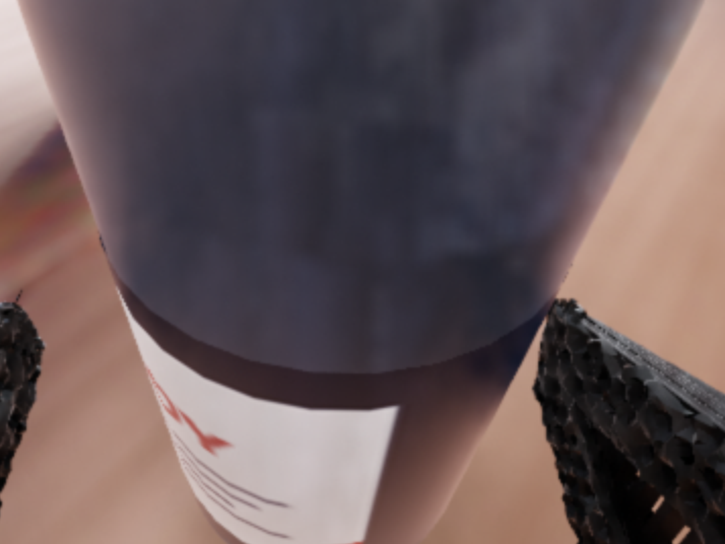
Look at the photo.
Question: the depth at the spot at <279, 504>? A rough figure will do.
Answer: 8 centimetres.

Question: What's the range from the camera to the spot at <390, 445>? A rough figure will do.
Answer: 7 centimetres.

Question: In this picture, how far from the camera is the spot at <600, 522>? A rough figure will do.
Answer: 9 centimetres.

